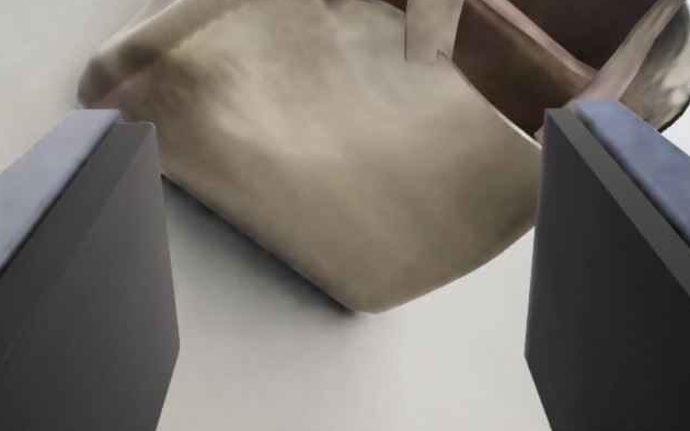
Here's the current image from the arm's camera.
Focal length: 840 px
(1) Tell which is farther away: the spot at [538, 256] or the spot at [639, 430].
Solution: The spot at [538, 256]
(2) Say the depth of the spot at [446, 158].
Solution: 393 millimetres
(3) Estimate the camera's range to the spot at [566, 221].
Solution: 63 millimetres
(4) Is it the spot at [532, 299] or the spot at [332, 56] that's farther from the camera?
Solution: The spot at [332, 56]
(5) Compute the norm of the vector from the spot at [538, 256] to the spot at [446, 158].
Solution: 323 millimetres
